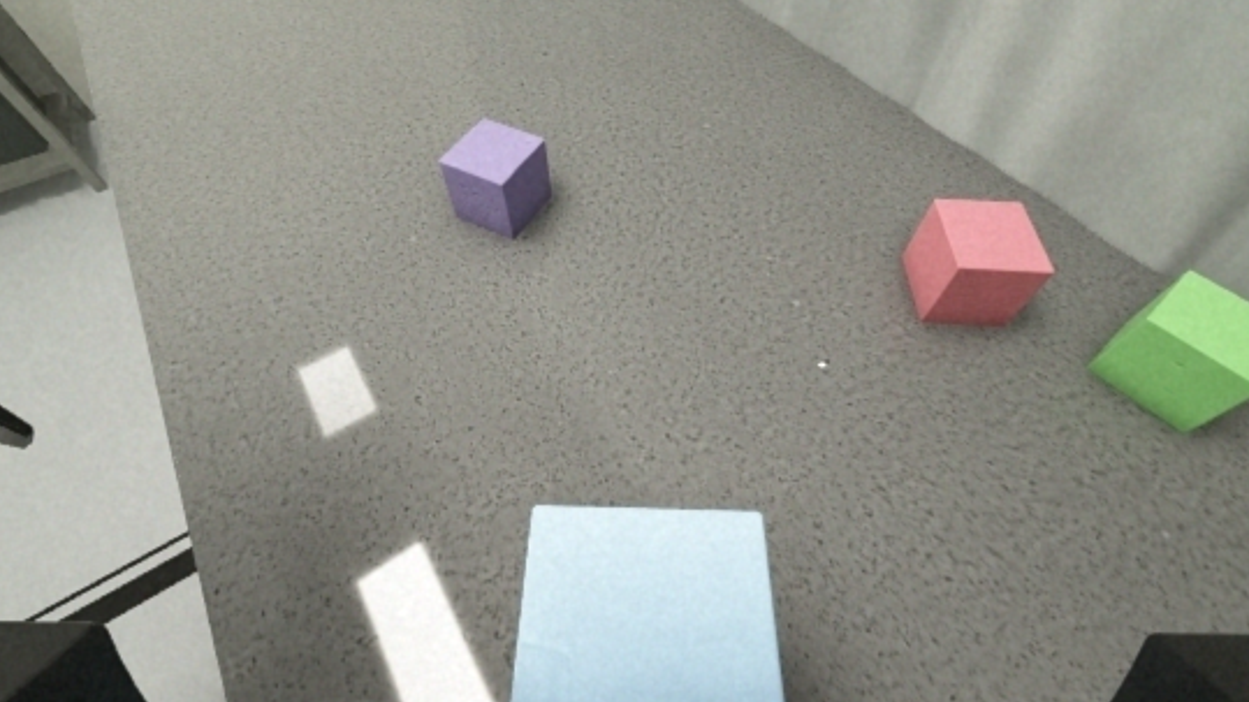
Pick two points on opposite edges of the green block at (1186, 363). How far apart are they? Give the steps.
Actual span ≈ 7.4 cm
Edges: (1153, 412), (1234, 294)
Apparent span = √((1234 − 1153)² + (412 − 294)²) = 143 px
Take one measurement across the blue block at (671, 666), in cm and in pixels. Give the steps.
Actual span ≈ 5.5 cm
Edges: (514, 662), (780, 669)
Apparent span = √((780 − 514)² + (669 − 662)²) = 266 px
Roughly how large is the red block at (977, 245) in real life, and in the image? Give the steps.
Actual span ≈ 7.7 cm
Edges: (977, 202), (977, 326)
Apparent span = 326 − 202 = 124 px
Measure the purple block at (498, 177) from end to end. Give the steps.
Actual span ≈ 8.0 cm
Edges: (443, 155), (548, 197)
Apparent span = √((548 − 443)² + (197 − 155)²) = 113 px
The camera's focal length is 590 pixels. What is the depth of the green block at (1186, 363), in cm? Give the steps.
Distance = focal length × actual span / apparent span = 590 × 7.4 / 143 = 30.5 cm
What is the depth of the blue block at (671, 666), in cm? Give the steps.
Distance = focal length × actual span / apparent span = 590 × 5.5 / 266 = 12.2 cm
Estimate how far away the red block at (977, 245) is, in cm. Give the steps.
Distance = focal length × actual span / apparent span = 590 × 7.7 / 124 = 36.6 cm
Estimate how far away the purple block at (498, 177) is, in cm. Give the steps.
Distance = focal length × actual span / apparent span = 590 × 8.0 / 113 = 41.8 cm
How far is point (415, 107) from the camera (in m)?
0.516
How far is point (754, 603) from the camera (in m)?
0.129
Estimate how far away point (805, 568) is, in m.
0.286
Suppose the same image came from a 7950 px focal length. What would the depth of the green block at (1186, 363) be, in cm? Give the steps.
Distance = focal length × actual span / apparent span = 7950 × 7.4 / 143 = 411.4 cm
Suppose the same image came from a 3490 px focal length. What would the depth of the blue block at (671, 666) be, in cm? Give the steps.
Distance = focal length × actual span / apparent span = 3490 × 5.5 / 266 = 72.2 cm
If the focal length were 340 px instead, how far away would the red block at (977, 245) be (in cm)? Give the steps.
Distance = focal length × actual span / apparent span = 340 × 7.7 / 124 = 21.1 cm
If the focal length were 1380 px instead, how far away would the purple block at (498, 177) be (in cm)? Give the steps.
Distance = focal length × actual span / apparent span = 1380 × 8.0 / 113 = 97.7 cm
